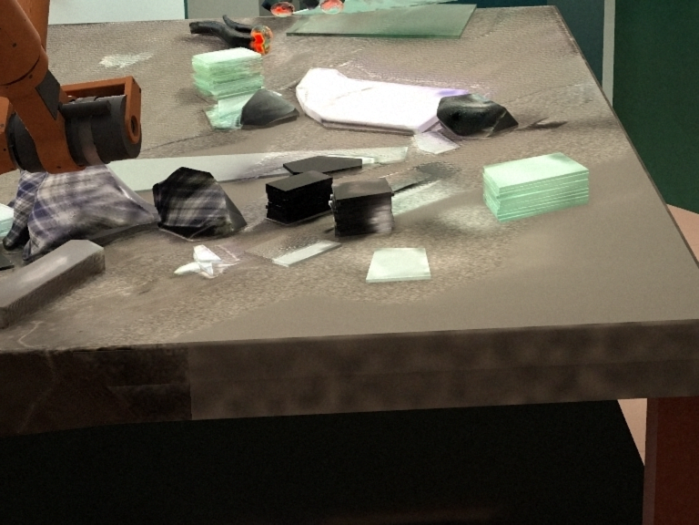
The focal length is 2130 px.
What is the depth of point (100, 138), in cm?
194.3
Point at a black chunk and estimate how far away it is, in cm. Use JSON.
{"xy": [479, 122], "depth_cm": 279.3}
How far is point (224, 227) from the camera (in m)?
2.499
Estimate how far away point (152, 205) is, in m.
2.527
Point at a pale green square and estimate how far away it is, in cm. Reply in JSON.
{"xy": [402, 264], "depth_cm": 239.3}
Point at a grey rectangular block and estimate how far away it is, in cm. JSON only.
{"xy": [22, 290], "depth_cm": 229.3}
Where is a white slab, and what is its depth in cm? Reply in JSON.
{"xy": [397, 115], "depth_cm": 284.4}
